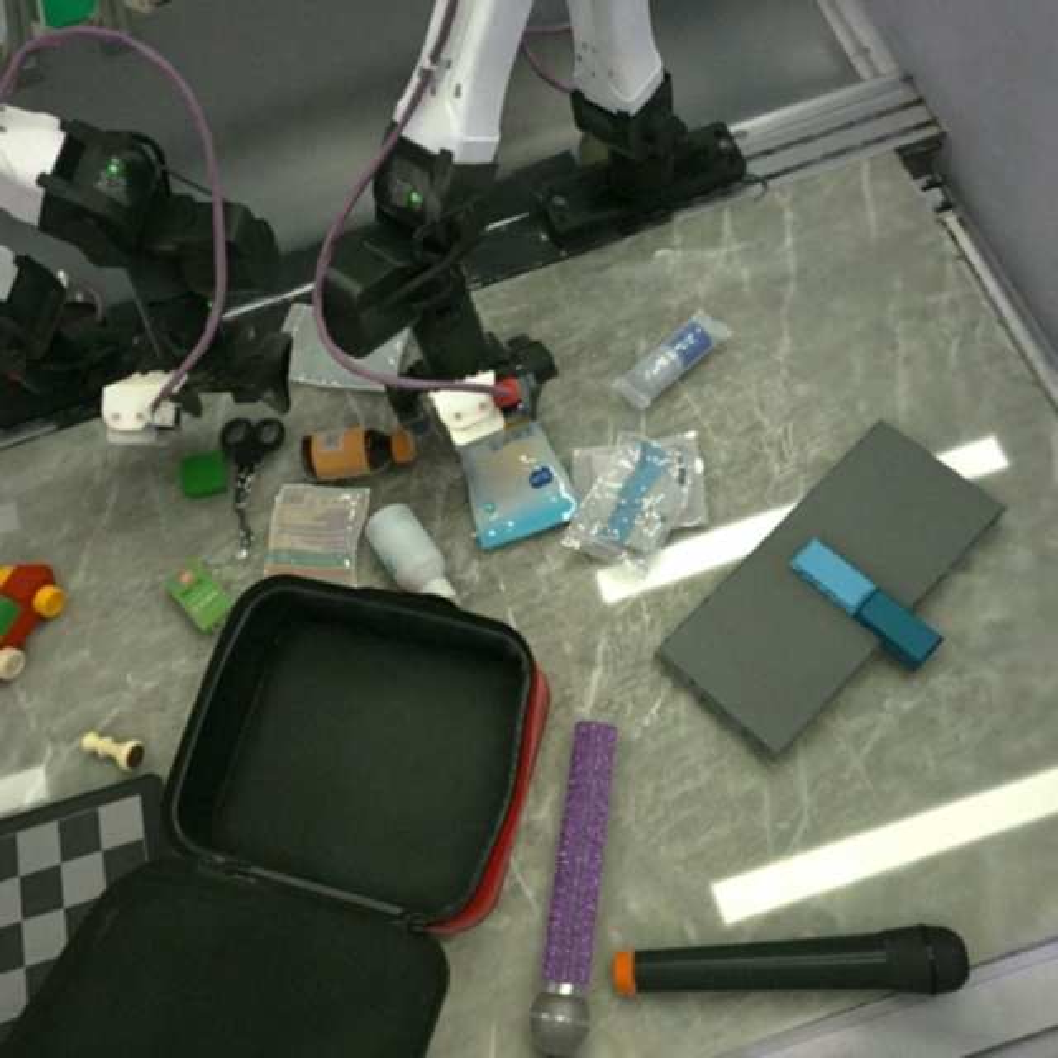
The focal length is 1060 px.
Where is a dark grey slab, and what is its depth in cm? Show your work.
Location: (890, 496)
Opposite edges: (713, 708), (942, 463)
Size in pixels = √((942 - 713)² + (708 - 463)²) = 335 px
True size ≈ 28.8 cm
Depth = focal length × true size / size in pixels = 1060 × 28.8 / 335 = 91.1 cm
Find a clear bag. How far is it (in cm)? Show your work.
Location: (660, 471)
Opposite edges: (603, 558), (665, 444)
Size in pixels = √((665 - 603)² + (558 - 444)²) = 130 px
True size ≈ 11.7 cm
Depth = focal length × true size / size in pixels = 1060 × 11.7 / 130 = 95.4 cm
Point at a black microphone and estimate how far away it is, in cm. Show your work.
Location: (933, 961)
Opposite edges: (614, 957), (968, 959)
Size in pixels = √((968 - 614)² + (959 - 957)²) = 354 px
True size ≈ 24.4 cm
Depth = focal length × true size / size in pixels = 1060 × 24.4 / 354 = 73.1 cm
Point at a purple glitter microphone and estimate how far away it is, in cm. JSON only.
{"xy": [595, 756], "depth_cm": 82.8}
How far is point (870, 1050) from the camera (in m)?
0.764
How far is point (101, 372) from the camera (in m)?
1.054
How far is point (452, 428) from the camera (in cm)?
80.7
